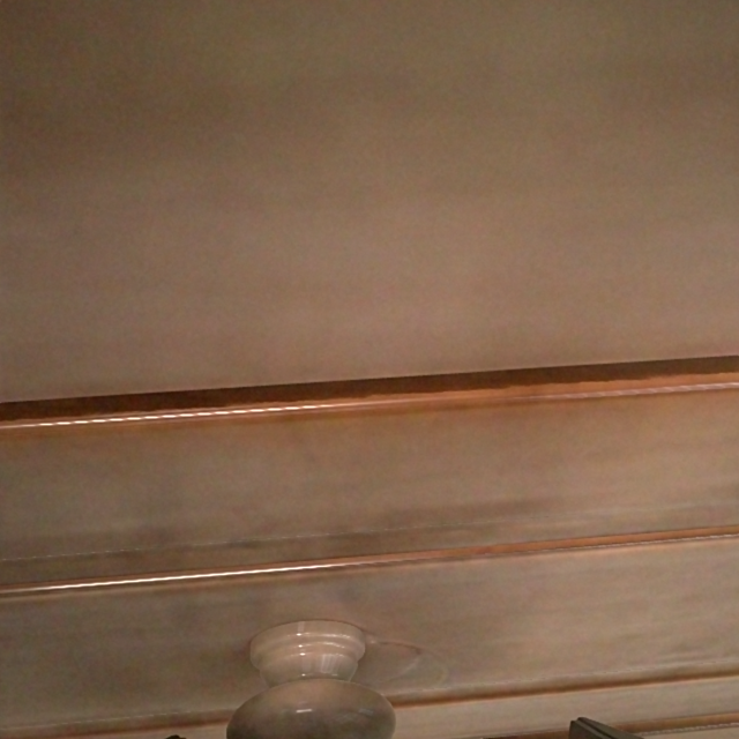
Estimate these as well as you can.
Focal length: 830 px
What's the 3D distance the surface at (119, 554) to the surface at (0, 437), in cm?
around 3.4 centimeters
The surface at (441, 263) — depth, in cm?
around 7.7 centimeters
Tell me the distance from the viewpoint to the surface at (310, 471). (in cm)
around 10.4 centimeters
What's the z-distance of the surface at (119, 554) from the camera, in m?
around 0.120 meters
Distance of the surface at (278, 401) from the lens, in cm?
around 9.5 centimeters
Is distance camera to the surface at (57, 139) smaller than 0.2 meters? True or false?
true
